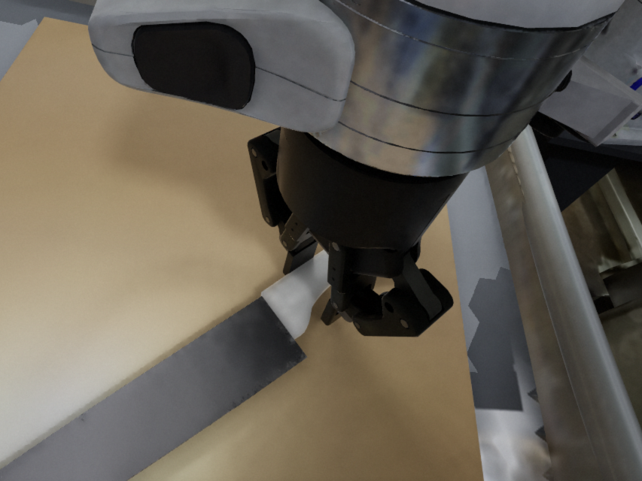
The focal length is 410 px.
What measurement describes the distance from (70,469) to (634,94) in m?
0.314

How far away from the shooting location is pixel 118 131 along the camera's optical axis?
13.40 inches

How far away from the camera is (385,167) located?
11.5 cm

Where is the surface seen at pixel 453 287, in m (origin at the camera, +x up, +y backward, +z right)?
(-0.038, -0.333, 0.108)

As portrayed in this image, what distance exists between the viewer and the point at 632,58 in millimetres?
487

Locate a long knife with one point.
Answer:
[116,439]

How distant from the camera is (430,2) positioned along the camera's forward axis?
0.251ft

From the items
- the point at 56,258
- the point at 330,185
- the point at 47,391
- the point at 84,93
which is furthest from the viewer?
the point at 84,93

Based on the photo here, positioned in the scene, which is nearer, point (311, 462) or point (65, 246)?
point (311, 462)

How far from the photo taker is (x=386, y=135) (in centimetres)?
10.5

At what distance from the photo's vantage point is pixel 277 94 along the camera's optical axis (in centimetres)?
10.6

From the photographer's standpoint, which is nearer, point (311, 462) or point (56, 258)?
point (311, 462)

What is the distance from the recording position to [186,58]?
0.339ft

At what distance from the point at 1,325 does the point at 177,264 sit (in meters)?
0.106

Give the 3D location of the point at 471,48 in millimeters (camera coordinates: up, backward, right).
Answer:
(39, -82, 30)

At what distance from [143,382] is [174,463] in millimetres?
49

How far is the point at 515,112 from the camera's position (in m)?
0.102

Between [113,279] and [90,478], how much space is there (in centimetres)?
11.8
